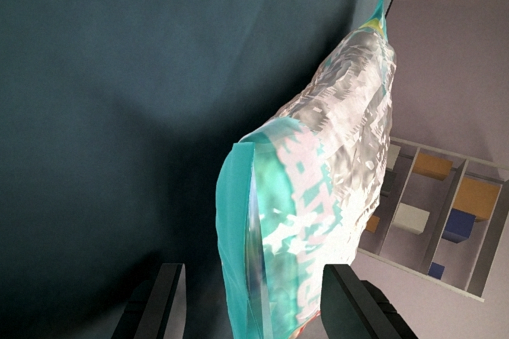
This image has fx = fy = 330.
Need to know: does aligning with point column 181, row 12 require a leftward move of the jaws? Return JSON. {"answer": true}
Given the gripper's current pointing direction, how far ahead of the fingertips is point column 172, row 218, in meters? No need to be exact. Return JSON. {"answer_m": 0.02}
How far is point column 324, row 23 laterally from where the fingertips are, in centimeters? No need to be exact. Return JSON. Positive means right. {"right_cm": 5}
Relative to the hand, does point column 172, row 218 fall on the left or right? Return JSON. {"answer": "left"}
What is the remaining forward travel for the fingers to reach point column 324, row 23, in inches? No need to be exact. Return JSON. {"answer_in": 5}
